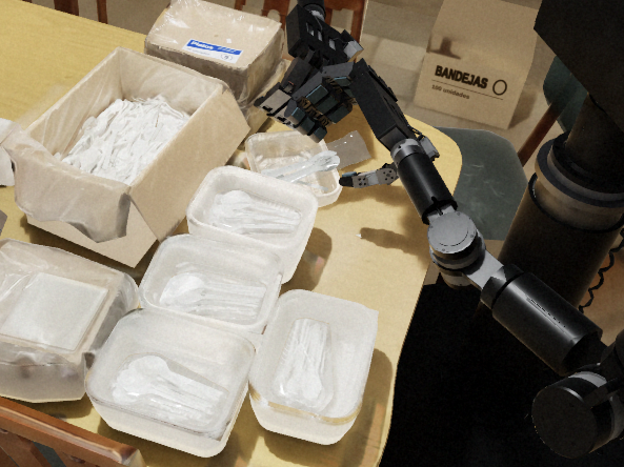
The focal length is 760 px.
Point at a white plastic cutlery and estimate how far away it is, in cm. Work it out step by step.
Location: (304, 372)
Edge pixels: (280, 357), (332, 370)
Apparent size = √((332 - 280)² + (370 - 357)²) = 54 px
Real size ≈ 7.2 cm
Depth = focal length × real size / apparent size = 760 × 7.2 / 54 = 101.3 cm
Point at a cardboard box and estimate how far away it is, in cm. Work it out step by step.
Location: (461, 77)
Edge pixels: (427, 45), (529, 71)
Apparent size = √((529 - 427)² + (71 - 45)²) = 105 px
Real size ≈ 37.1 cm
Depth = focal length × real size / apparent size = 760 × 37.1 / 105 = 268.5 cm
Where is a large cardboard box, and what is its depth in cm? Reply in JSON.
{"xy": [67, 210], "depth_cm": 106.5}
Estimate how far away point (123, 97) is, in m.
1.379
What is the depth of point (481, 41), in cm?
272.7
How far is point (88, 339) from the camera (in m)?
0.977
